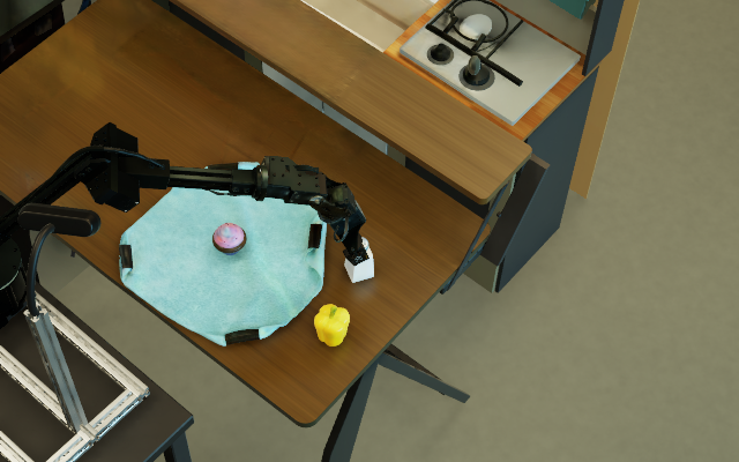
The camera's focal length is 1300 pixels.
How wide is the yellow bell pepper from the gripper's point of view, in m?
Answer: I'd estimate 0.05 m.
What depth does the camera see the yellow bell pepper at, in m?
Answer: Maybe 1.83 m.
